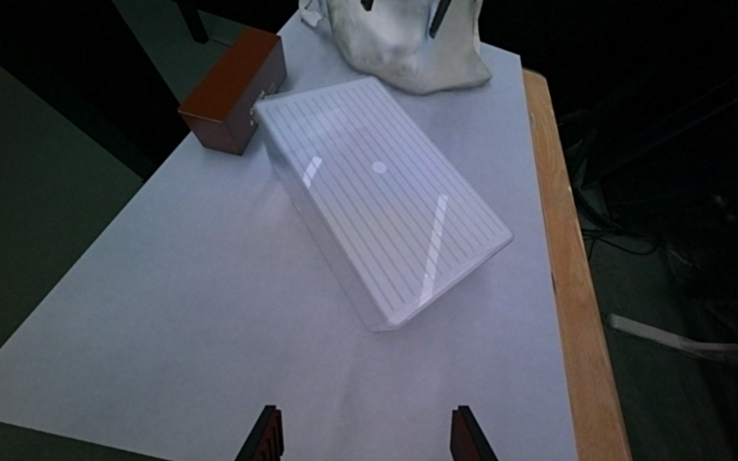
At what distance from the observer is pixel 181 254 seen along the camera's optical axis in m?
0.21

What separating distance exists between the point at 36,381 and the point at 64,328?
3.6cm

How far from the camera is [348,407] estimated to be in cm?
18.8

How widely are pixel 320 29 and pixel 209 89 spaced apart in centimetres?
30.8

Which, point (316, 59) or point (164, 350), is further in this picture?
point (316, 59)

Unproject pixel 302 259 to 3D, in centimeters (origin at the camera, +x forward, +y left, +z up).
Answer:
(23.3, 7.2, -3.2)

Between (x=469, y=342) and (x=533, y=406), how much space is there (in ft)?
0.27

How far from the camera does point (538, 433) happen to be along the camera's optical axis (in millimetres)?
204

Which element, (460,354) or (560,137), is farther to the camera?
(560,137)

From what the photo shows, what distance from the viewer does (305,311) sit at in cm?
21.3

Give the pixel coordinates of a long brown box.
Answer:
(216, 105)

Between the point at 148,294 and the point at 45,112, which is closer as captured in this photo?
the point at 148,294

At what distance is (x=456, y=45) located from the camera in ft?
1.18

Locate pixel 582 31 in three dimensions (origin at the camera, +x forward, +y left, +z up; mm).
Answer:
(1117, -1110, 1038)

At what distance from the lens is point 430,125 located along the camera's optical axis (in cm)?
36.0

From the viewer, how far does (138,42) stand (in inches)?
16.84

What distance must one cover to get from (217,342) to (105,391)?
0.08 metres

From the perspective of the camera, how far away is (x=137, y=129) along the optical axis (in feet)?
1.54

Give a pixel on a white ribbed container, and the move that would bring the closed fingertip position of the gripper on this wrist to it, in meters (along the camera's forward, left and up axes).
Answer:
[418,207], offset (0.090, -0.046, 0.108)
